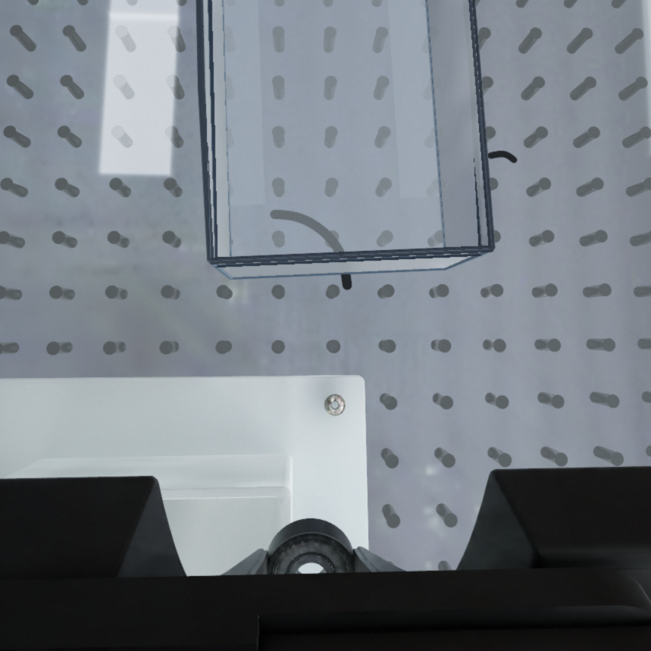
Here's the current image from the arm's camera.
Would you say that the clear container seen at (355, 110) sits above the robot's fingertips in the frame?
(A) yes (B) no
(A) yes
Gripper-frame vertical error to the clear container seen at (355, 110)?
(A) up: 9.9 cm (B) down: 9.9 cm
(A) up: 9.9 cm
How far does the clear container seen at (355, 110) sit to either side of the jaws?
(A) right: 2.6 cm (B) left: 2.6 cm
(A) right: 2.6 cm
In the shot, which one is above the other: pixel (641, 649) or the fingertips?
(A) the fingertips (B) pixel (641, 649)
(A) the fingertips
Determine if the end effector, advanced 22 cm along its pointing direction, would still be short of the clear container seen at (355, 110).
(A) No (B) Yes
(A) No
